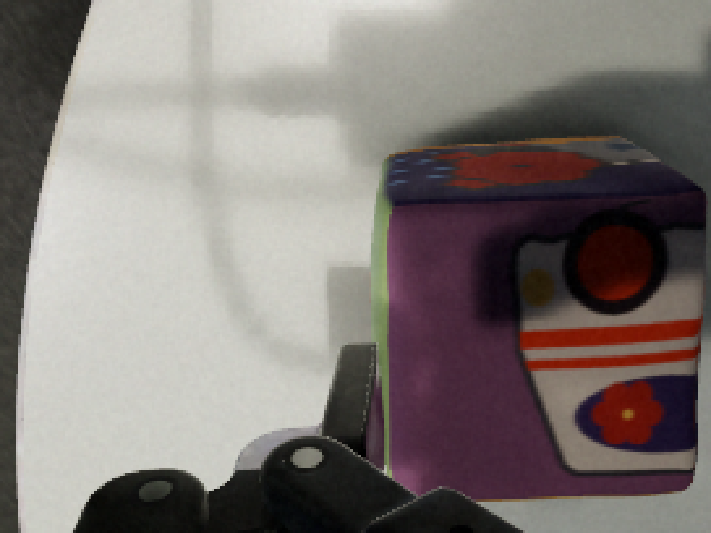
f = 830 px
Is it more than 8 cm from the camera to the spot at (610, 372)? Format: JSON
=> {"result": true}
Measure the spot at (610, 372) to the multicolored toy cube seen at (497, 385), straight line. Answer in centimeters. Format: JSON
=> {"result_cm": 2.6}
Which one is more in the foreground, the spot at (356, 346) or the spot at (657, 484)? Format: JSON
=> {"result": "spot at (356, 346)"}
